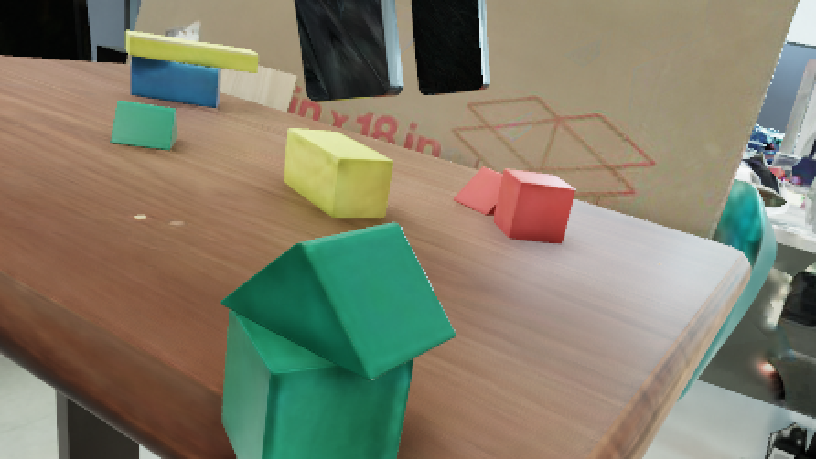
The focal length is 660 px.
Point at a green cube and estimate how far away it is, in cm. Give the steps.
Pixel: (332, 439)
Endpoints: (223, 402), (400, 435)
Size in the image = √((400 − 223)² + (435 − 402)²) = 180 px
Physical size ≈ 3.8 cm
Distance = focal length × physical size / size in the image = 660 × 3.8 / 180 = 13.9 cm
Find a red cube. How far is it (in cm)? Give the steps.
Pixel: (527, 194)
Endpoints: (497, 200), (568, 214)
Size in the image = √((568 − 497)² + (214 − 200)²) = 72 px
Physical size ≈ 3.8 cm
Distance = focal length × physical size / size in the image = 660 × 3.8 / 72 = 34.8 cm
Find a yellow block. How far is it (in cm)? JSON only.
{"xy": [310, 154], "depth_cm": 31.9}
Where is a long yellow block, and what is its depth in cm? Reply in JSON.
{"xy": [202, 50], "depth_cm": 49.5}
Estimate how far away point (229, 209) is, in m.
0.291
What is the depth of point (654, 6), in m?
0.452
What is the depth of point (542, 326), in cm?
23.6
